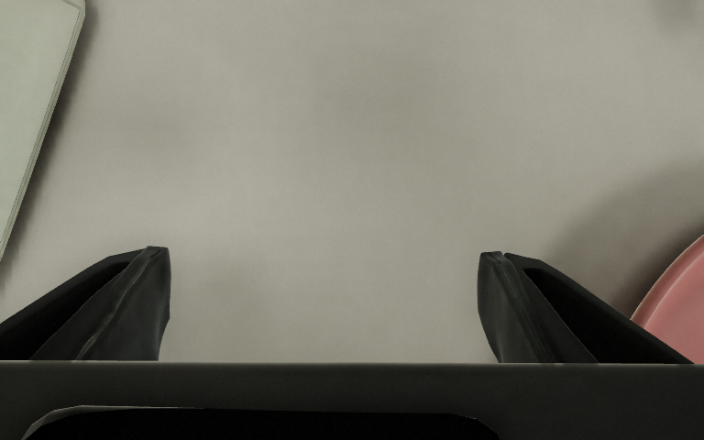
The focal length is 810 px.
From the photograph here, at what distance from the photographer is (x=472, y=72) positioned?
7.63 inches

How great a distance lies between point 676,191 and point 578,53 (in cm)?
4.4

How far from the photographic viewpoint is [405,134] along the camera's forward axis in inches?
7.26

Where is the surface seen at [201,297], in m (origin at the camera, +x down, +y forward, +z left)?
(0.015, 0.161, 0.030)

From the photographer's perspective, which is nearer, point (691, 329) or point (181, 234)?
point (181, 234)

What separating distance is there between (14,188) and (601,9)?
150 mm

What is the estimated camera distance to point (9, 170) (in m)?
0.146

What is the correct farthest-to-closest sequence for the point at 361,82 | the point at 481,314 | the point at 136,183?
the point at 361,82, the point at 136,183, the point at 481,314

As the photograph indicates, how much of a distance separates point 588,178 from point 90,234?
4.65 inches

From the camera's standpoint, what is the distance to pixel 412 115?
7.32 inches

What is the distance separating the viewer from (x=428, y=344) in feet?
0.582

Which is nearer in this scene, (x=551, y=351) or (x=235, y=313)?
(x=551, y=351)

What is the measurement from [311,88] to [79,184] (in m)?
0.053

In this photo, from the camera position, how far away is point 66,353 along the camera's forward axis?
3.11 inches

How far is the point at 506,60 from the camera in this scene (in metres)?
0.198

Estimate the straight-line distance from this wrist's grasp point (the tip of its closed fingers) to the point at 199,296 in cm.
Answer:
5.2

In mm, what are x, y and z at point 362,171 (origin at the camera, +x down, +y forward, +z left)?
(-11, 179, -2)

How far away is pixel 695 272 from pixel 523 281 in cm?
10.7

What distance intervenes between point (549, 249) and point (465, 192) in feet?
0.083

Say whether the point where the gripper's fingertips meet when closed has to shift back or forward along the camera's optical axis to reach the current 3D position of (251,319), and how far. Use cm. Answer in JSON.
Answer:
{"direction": "forward", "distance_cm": 4.8}

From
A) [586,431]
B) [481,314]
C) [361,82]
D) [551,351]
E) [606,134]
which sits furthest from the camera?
[606,134]

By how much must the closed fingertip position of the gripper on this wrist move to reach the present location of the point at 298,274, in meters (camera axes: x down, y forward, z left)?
(0.002, 0.053, 0.008)

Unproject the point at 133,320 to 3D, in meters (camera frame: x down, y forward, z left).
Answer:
(0.012, 0.097, 0.026)

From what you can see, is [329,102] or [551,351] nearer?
[551,351]

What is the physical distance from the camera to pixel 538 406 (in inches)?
1.15

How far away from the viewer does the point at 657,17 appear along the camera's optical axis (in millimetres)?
218

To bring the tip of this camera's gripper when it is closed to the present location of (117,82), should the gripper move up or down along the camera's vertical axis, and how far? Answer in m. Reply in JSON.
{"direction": "up", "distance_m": 0.037}
